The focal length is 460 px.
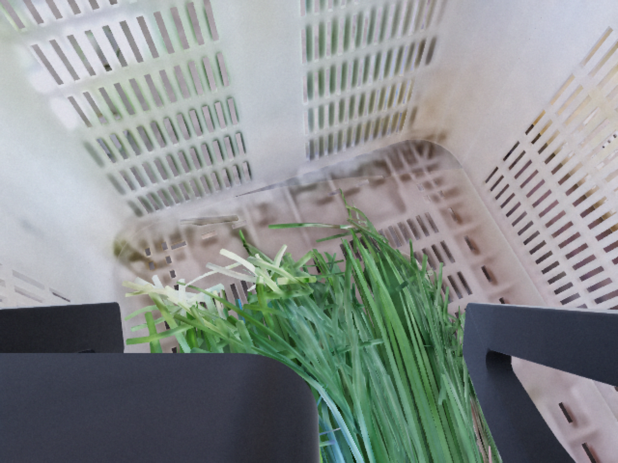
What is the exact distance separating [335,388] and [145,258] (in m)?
0.247

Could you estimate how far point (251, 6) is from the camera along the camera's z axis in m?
0.322

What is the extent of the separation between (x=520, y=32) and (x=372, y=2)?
0.429ft

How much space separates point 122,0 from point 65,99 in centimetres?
8.9

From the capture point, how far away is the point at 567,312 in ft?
0.237

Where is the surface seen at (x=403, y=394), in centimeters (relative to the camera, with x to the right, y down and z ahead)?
(8.0, 13.9, 38.7)

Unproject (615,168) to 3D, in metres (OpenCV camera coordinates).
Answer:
(0.227, -0.047, 0.338)

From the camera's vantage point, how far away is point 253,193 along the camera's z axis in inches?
20.41

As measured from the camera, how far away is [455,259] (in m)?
0.488

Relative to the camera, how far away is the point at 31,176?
343mm

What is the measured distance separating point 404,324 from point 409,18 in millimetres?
268

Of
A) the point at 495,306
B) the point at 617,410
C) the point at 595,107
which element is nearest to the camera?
the point at 495,306

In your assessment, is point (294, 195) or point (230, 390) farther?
point (294, 195)

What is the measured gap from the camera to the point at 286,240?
495 millimetres

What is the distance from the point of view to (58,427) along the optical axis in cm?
2.9

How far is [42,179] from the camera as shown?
356 mm

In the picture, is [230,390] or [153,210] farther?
[153,210]
